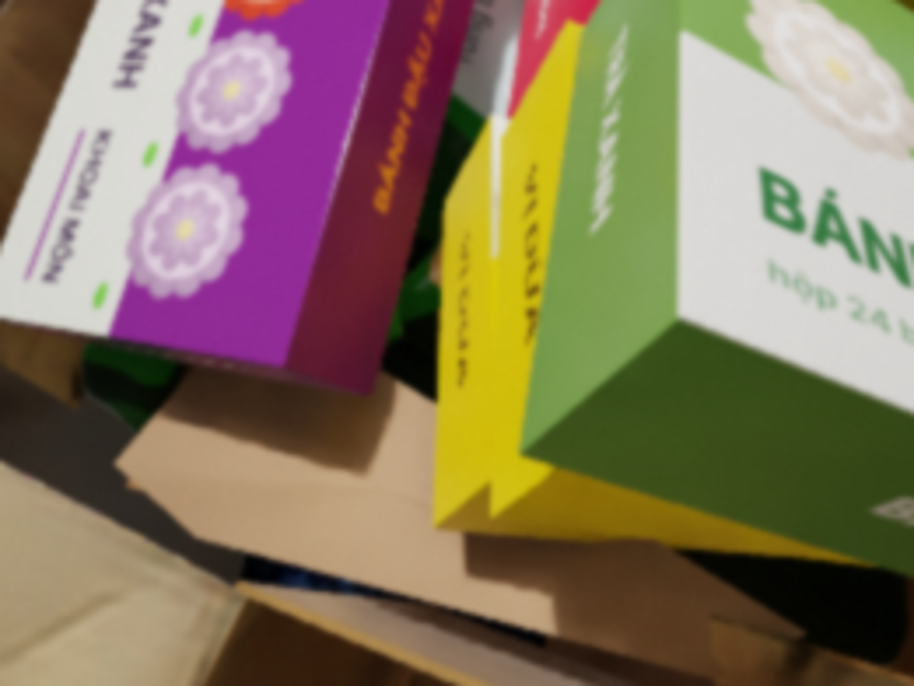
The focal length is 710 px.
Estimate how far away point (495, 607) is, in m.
0.242
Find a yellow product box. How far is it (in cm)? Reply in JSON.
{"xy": [471, 393], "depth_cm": 21.1}
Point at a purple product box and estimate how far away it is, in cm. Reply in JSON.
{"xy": [250, 5], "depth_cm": 25.3}
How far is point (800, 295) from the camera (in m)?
0.102
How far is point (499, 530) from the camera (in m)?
0.223
